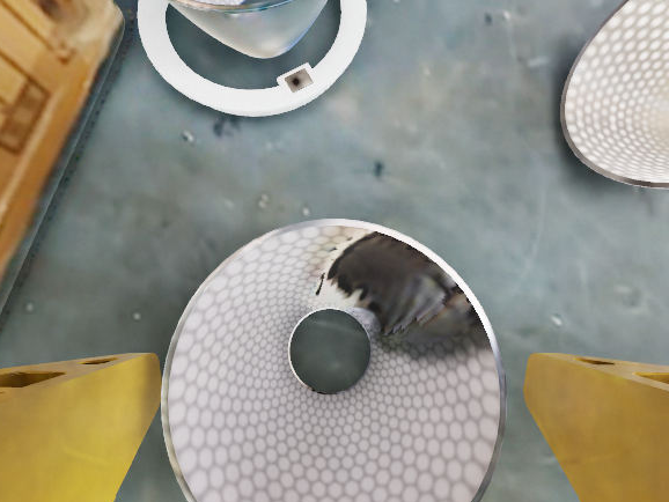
**Which is closer: the white trim ring near (x=190, y=83), the silver reflector near (x=416, y=463)? Return JSON.**
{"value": "silver reflector"}

**Give the depth of the spot at (x=664, y=80) relative to the camera. Measure in cm. Return JSON.**
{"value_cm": 12.8}

**What distance is the spot at (x=620, y=36) from the camera at in cm? Return JSON.**
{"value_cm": 12.0}

